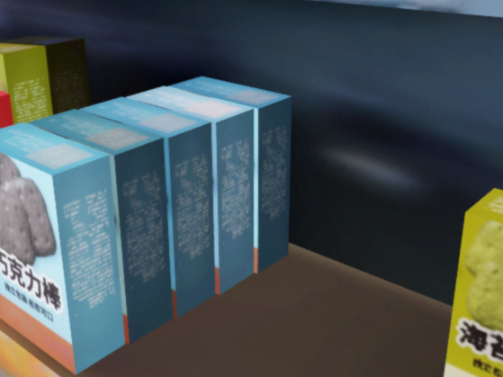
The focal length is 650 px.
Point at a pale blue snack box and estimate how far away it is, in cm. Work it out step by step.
Location: (150, 305)
Opposite edges: (87, 112), (171, 301)
Apparent size = √((171 - 87)² + (301 - 112)²) = 207 px
Physical size ≈ 14.2 cm
Depth = focal length · physical size / apparent size = 650 · 14.2 / 207 = 44.6 cm
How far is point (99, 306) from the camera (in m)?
0.40
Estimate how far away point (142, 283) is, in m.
0.42
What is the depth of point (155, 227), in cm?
41.9
